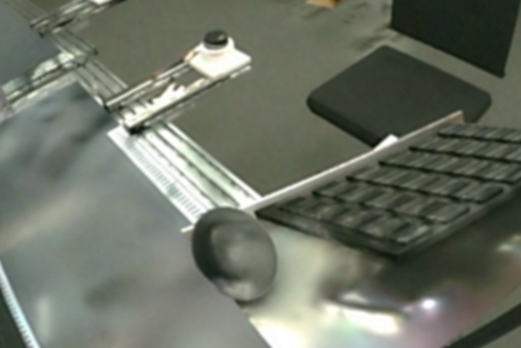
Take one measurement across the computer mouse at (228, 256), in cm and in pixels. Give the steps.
Physical span: about 5.6 cm
Edge pixels: (201, 275), (266, 231)
Span in the image = sqrt((266 - 201)^2 + (275 - 231)^2) = 78 px
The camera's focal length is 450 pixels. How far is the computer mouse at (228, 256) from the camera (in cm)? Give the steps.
Distance = focal length * physical span / span in the image = 450 * 5.6 / 78 = 32.3 cm
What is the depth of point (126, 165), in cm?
92.1
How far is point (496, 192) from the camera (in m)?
0.279
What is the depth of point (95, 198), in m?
0.859
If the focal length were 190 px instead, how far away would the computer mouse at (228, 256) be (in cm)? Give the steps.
Distance = focal length * physical span / span in the image = 190 * 5.6 / 78 = 13.6 cm
